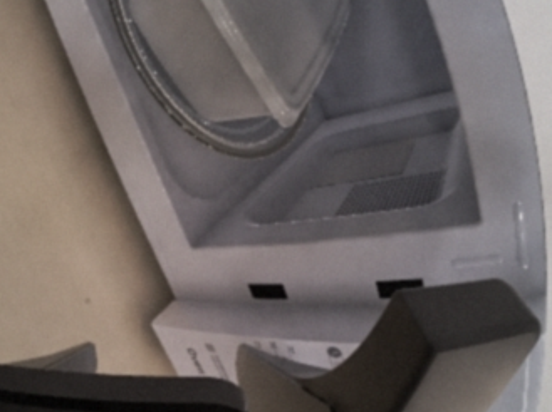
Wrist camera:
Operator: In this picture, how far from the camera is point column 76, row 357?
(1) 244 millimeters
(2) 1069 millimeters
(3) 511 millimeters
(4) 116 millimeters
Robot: 4
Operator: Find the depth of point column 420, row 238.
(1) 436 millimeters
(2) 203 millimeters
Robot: 2
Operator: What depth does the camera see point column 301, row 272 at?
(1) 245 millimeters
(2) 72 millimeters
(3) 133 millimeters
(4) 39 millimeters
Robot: 1
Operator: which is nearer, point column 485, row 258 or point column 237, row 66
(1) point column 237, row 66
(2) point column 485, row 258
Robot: 2
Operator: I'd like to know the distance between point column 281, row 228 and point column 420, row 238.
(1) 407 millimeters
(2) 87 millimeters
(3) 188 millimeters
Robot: 2
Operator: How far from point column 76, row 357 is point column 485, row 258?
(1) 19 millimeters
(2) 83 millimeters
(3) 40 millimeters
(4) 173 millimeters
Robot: 4
